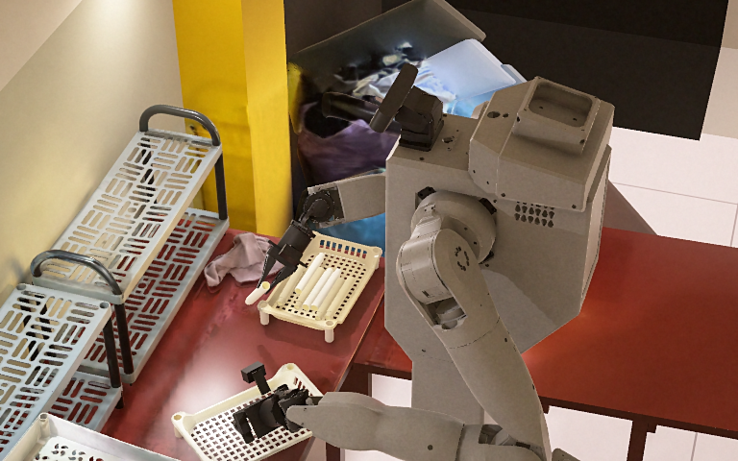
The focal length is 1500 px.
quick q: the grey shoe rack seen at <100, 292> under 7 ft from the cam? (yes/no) no
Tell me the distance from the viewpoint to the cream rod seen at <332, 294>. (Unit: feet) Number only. 11.4
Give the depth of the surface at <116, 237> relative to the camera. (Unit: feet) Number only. 10.7
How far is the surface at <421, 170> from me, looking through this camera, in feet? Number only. 9.0
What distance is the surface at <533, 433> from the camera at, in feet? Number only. 9.0
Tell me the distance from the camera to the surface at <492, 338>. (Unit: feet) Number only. 8.8
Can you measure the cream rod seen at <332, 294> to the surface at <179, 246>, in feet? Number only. 1.3
